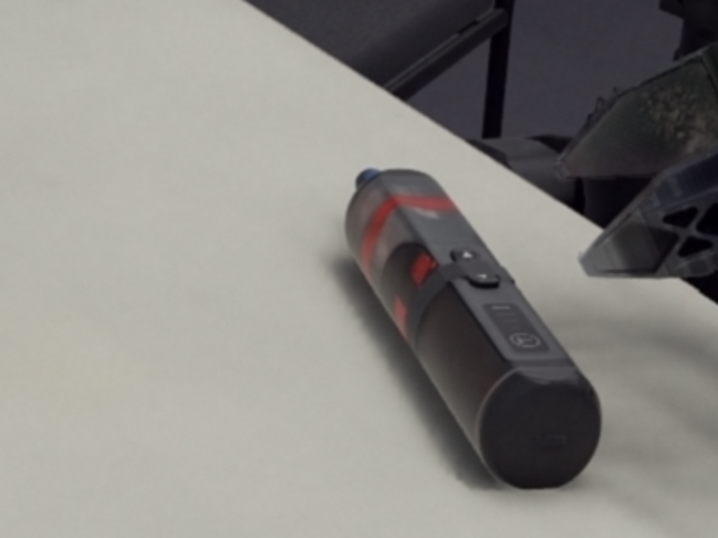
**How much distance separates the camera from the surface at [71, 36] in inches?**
Approx. 34.3 inches.

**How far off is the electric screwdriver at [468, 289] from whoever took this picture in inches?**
Approx. 23.3 inches.

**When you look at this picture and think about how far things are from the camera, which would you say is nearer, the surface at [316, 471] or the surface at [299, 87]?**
The surface at [316, 471].

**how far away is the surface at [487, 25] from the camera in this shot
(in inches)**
Approx. 85.7 inches.

